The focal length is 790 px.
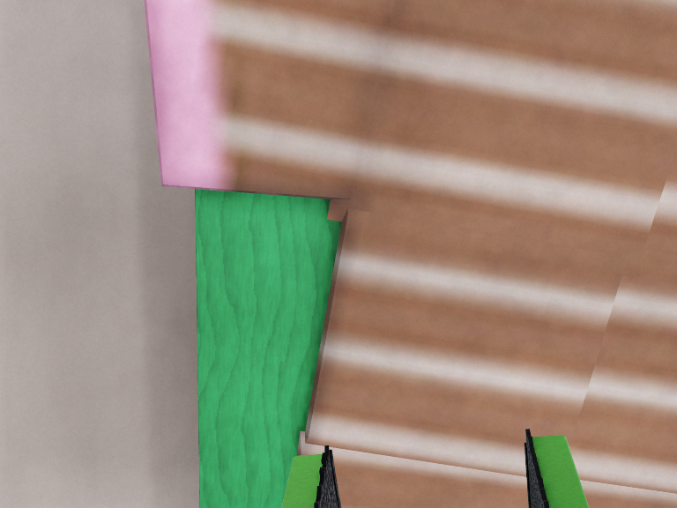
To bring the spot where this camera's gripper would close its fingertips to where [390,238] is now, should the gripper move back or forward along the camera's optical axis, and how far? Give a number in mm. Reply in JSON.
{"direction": "forward", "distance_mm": 48}

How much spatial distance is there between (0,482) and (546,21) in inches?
12.70

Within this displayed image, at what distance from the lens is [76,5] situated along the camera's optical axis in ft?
0.95

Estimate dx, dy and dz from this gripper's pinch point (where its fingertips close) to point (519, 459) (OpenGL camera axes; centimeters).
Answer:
(3.4, -1.2, -7.1)

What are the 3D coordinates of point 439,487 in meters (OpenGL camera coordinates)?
(0.030, -0.069, -0.232)

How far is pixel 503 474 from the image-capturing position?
0.23 metres

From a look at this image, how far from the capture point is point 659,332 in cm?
21.0

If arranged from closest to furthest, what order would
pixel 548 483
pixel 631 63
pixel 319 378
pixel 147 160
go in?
1. pixel 548 483
2. pixel 631 63
3. pixel 319 378
4. pixel 147 160

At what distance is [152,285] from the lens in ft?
1.08

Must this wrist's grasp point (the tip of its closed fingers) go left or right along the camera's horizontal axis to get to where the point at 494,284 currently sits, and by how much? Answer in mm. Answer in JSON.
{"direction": "right", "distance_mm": 23}

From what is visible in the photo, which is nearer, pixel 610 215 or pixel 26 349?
pixel 610 215

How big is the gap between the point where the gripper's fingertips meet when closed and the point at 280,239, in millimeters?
82

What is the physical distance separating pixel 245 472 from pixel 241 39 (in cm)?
12.8

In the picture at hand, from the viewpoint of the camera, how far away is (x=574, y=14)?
0.597 ft

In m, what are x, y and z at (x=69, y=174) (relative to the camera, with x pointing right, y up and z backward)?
(-0.107, 0.032, -0.312)

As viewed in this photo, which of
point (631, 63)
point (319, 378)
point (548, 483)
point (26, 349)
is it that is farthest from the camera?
point (26, 349)

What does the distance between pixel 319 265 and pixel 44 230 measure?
0.16 meters

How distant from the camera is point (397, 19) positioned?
184 millimetres

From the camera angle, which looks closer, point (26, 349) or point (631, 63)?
point (631, 63)

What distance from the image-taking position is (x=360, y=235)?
8.04 inches

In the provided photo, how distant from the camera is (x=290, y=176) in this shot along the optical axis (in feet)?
0.65

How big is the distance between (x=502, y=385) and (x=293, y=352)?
0.06m

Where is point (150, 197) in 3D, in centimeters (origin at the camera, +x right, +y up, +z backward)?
(-7.5, 2.2, -31.5)

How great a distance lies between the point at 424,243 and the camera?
204 millimetres

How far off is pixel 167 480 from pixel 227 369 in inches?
6.43

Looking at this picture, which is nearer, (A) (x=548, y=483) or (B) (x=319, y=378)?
(A) (x=548, y=483)
